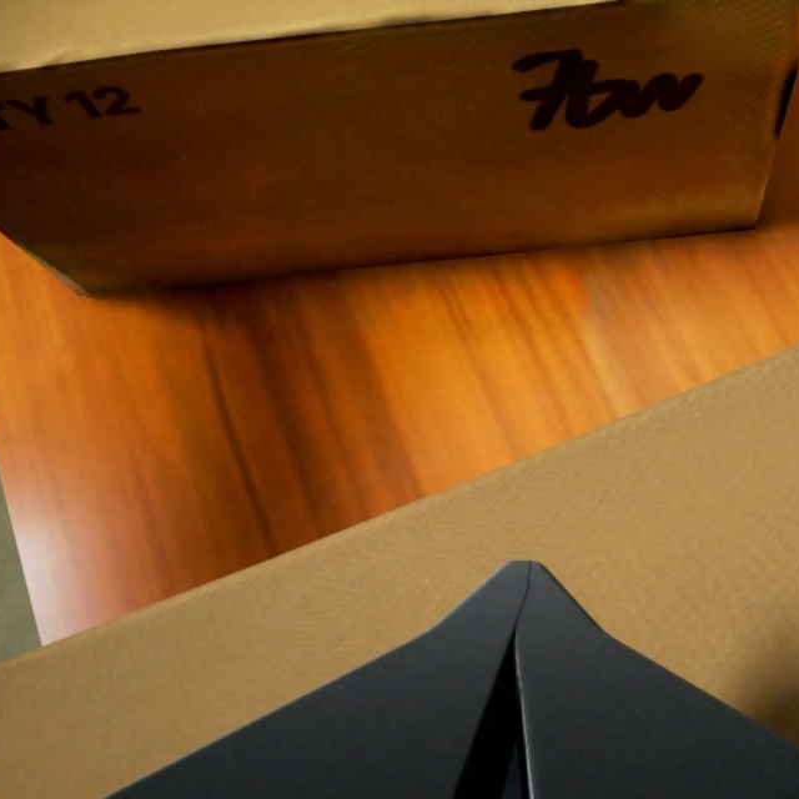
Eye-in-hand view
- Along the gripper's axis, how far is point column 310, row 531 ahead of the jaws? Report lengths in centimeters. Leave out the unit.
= 26.8
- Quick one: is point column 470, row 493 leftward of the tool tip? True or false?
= True.
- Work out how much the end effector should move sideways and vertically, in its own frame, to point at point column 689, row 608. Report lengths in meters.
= 0.027 right, then 0.037 down
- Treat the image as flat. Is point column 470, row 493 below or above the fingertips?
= Above.
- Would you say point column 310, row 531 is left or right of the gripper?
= left
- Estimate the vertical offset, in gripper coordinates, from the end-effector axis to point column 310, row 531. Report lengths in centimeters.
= 14.3 down
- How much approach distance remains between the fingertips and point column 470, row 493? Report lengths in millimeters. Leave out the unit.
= 115
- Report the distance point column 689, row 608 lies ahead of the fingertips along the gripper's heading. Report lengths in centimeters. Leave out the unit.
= 5.6
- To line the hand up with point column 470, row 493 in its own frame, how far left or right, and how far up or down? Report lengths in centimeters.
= 1.5 left, then 4.5 down
